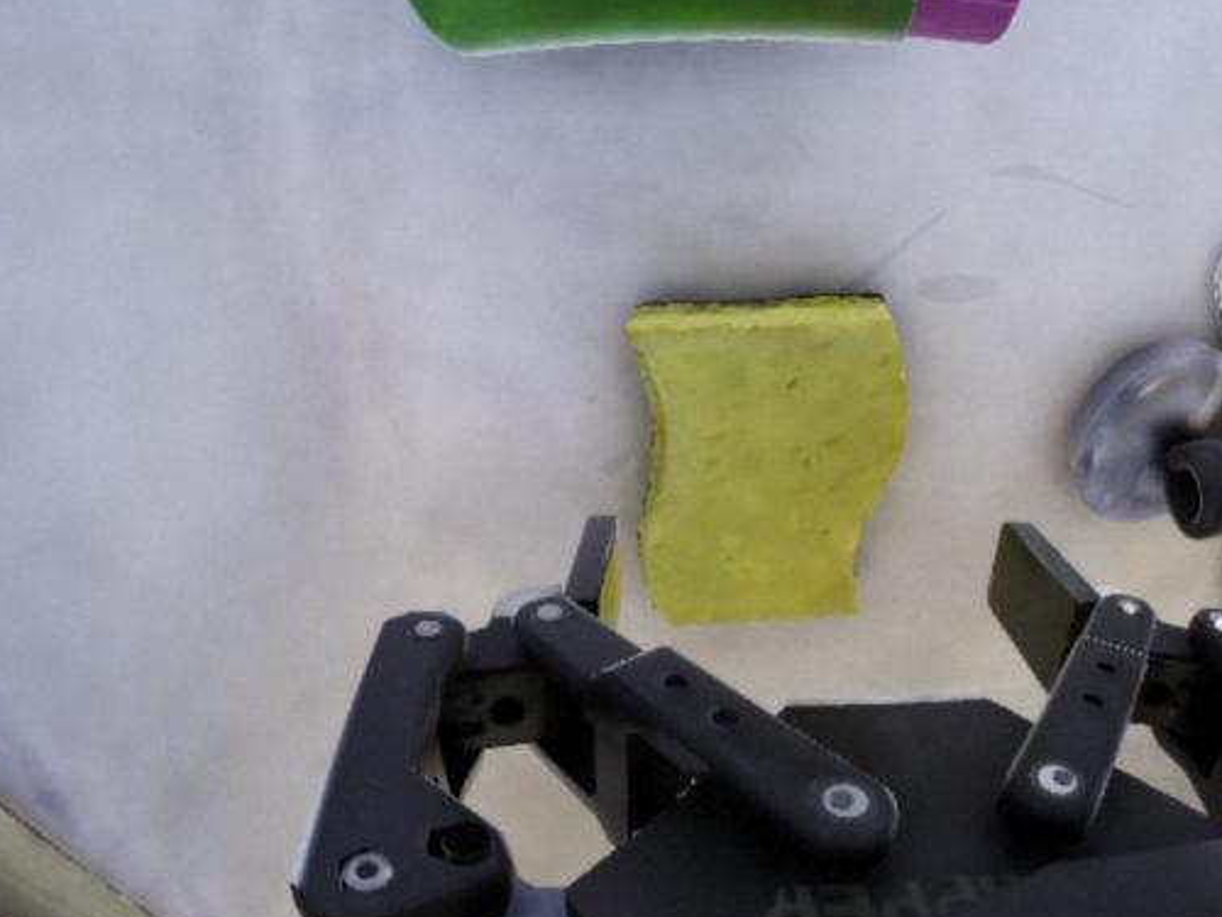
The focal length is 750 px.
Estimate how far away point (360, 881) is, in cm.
6.2
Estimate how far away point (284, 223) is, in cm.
15.8
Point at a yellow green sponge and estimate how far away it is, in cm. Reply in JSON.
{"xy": [775, 436], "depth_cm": 20.7}
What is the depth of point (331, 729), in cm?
19.9
